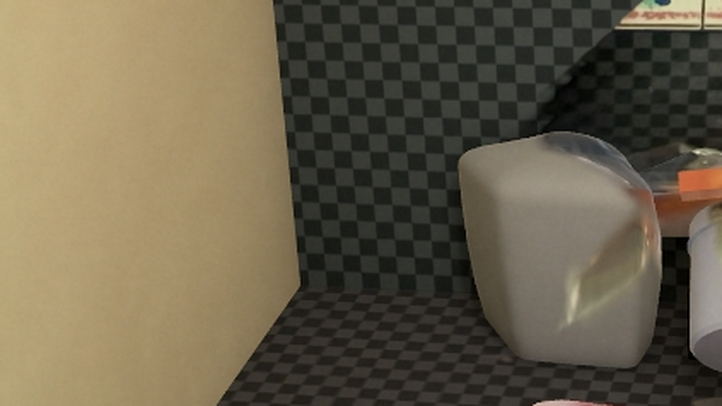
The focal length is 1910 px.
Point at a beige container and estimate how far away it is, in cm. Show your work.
Position in the image: (541, 205)
Opposite edges: (550, 133), (579, 364)
Span in the image = √((579 − 550)² + (364 − 133)²) = 233 px
Real span ≈ 21.3 cm
Depth = focal length × real span ÷ span in the image = 1910 × 21.3 ÷ 233 = 174.6 cm
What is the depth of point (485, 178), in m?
1.727
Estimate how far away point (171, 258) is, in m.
1.583
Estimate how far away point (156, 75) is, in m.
1.540
